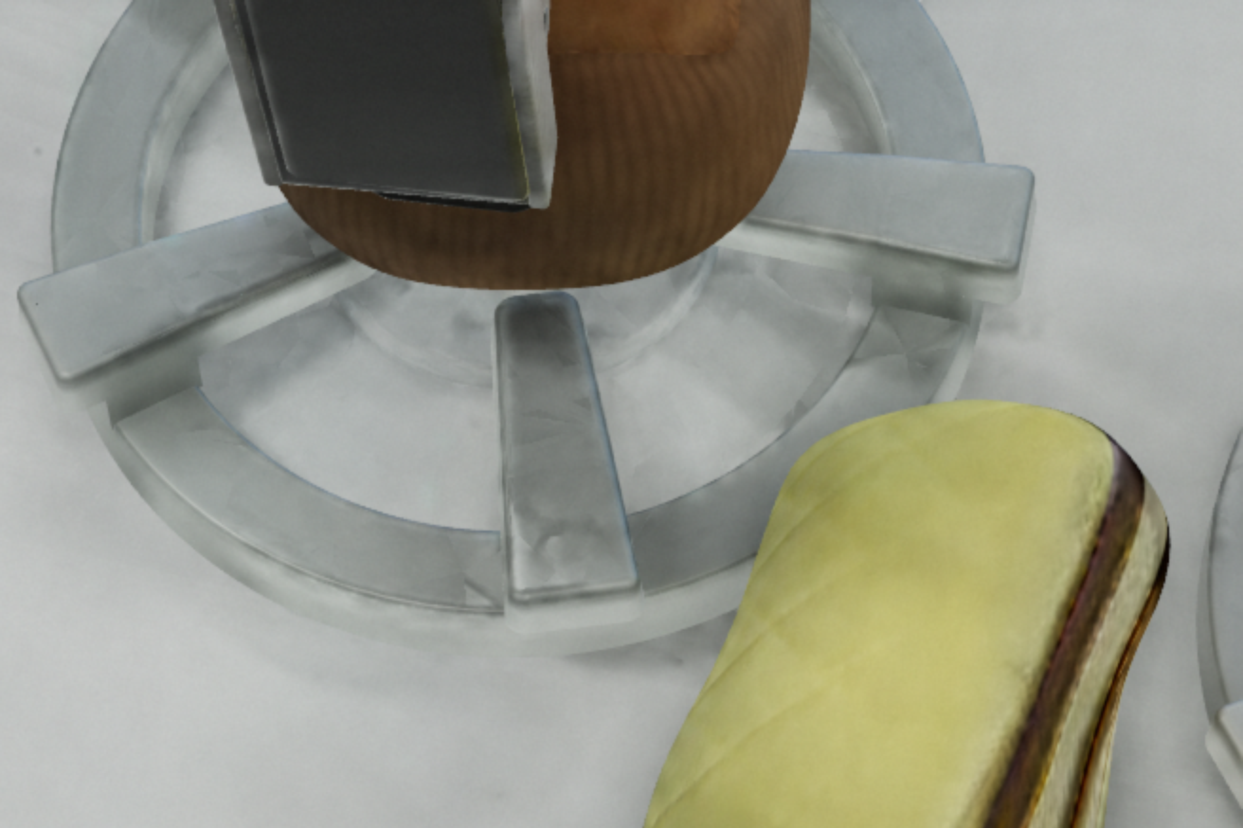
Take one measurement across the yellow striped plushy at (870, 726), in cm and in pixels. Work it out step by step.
Real size ≈ 5.3 cm
Edges: (702, 687), (1108, 781)
Size in pixels = √((1108 - 702)² + (781 - 687)²) = 417 px
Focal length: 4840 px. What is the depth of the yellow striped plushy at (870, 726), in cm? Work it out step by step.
Depth = focal length × real size / size in pixels = 4840 × 5.3 / 417 = 61.5 cm
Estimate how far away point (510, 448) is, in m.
0.64
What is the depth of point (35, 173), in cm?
69.3
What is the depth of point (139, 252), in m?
0.66
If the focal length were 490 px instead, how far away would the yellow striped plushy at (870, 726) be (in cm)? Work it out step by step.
Depth = focal length × real size / size in pixels = 490 × 5.3 / 417 = 6.2 cm
